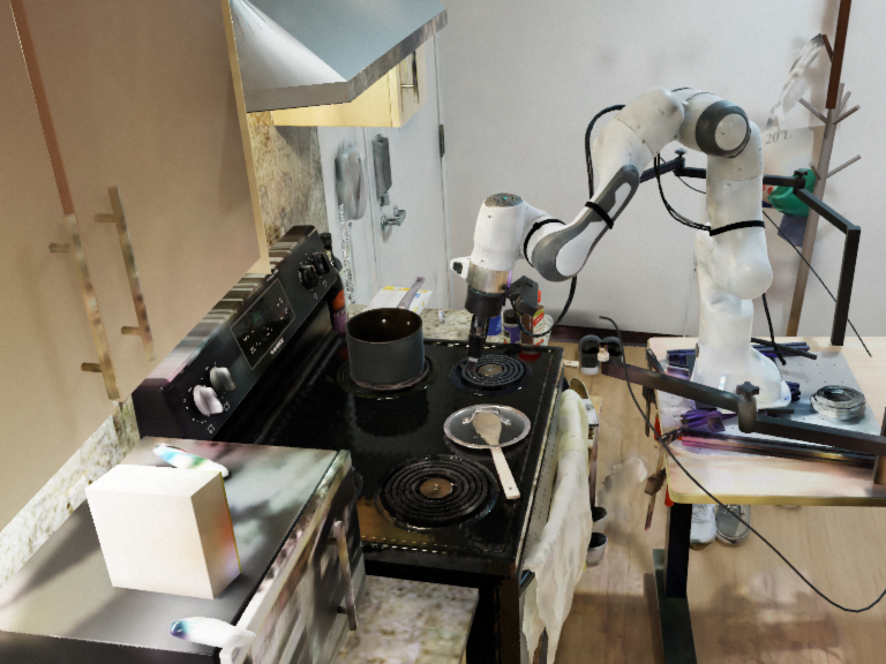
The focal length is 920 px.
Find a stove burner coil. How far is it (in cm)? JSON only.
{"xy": [434, 499], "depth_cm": 169.8}
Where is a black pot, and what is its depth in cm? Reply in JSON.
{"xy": [400, 347], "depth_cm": 202.2}
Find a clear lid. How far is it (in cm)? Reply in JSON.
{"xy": [492, 419], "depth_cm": 189.8}
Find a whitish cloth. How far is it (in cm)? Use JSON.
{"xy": [553, 573], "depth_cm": 168.9}
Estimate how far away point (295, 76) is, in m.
1.27
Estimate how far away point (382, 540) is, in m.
1.61
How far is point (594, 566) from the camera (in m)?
2.86
